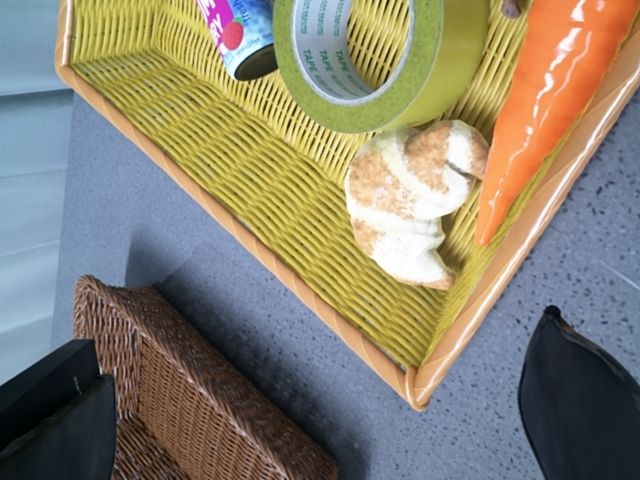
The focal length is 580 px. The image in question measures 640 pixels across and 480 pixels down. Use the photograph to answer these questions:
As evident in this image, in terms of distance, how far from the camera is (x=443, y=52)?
0.864ft

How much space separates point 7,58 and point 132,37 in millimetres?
179

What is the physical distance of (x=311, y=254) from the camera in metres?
0.359

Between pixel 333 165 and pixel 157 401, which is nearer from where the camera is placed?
pixel 333 165

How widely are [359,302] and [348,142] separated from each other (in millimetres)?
104

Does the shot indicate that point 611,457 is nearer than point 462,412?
Yes

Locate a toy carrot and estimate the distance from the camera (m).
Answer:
(554, 60), 0.226 m

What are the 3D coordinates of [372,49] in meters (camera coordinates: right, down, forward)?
(0.031, -0.112, 0.337)

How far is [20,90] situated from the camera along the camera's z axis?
570mm

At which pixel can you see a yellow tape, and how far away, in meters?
(338, 103), 0.303 meters

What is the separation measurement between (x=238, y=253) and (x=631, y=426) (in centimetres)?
41.1

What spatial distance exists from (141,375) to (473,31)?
0.487 metres

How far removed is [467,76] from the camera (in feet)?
0.961

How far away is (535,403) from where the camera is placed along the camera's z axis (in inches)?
4.30

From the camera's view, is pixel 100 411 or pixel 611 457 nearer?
pixel 611 457

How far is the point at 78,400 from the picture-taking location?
10.2 centimetres

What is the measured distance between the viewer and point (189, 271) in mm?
527

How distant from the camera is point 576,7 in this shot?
21.5 cm

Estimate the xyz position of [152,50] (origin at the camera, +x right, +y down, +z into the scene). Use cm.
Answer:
(-13.2, -15.0, 45.8)
